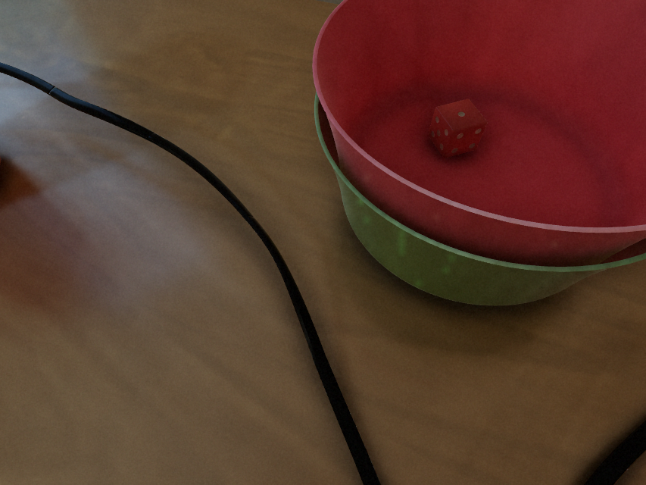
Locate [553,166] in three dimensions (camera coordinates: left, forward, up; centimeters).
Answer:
(-8.8, 15.3, 2.9)

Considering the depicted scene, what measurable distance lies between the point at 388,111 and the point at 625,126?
8.4cm

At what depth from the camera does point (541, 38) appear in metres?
0.154

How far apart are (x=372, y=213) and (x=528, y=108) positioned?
10.6 centimetres

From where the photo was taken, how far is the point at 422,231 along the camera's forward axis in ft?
0.348

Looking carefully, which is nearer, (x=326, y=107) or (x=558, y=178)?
(x=326, y=107)

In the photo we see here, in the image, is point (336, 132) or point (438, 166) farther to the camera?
point (438, 166)

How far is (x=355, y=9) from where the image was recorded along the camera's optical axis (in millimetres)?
136

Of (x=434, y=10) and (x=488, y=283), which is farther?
(x=434, y=10)

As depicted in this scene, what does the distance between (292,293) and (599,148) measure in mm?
128

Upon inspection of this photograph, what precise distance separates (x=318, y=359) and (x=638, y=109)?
138 mm

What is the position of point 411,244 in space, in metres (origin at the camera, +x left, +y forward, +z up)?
(-0.024, 0.108, -0.001)

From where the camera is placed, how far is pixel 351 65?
0.144 meters

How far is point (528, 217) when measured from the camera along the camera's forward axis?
141 millimetres

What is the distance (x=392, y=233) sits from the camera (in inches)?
4.34

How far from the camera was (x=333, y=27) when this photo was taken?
0.129 meters

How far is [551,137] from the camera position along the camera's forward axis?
0.161 m
